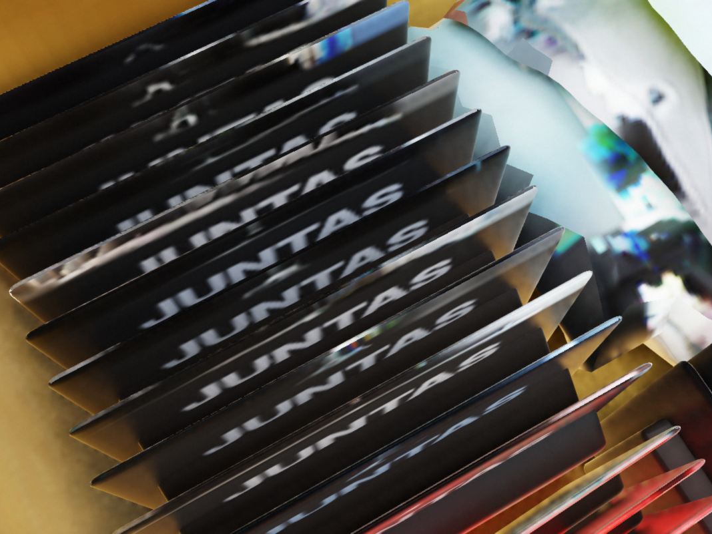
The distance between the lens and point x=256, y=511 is 0.249 meters.
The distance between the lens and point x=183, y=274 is 0.244 meters.
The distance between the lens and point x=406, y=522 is 0.242 meters.
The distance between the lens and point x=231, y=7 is 0.271 meters.
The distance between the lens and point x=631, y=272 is 0.281 meters.
